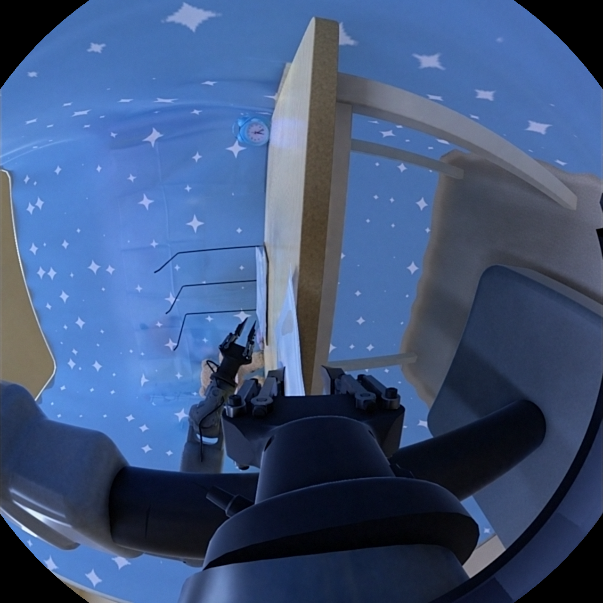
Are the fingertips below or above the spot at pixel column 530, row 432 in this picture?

The fingertips appear above the spot at pixel column 530, row 432 in the picture.

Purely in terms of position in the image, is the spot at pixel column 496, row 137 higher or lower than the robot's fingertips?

The spot at pixel column 496, row 137 is higher in the image.

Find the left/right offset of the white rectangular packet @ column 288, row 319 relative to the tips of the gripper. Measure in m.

The lateral offset of the white rectangular packet @ column 288, row 319 from the gripper fingertips is 0.014 metres left.

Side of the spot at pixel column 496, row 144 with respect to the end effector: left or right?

To grasp the spot at pixel column 496, row 144, the jaws have to slide right.

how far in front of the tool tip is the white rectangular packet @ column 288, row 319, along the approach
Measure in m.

Projected onto the approach axis, the distance from the fingertips to the white rectangular packet @ column 288, row 319 comes to 0.081 metres.

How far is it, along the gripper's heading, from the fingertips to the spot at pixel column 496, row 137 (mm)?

Projected onto the approach axis, the distance from the fingertips to the spot at pixel column 496, row 137 comes to 24 millimetres.

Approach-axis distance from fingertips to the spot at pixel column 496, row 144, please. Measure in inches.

The gripper's remaining advance to be level with the spot at pixel column 496, row 144 is 1.1 inches.

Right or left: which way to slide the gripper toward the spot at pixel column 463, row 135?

In this image, the spot at pixel column 463, row 135 sits on the gripper's right.

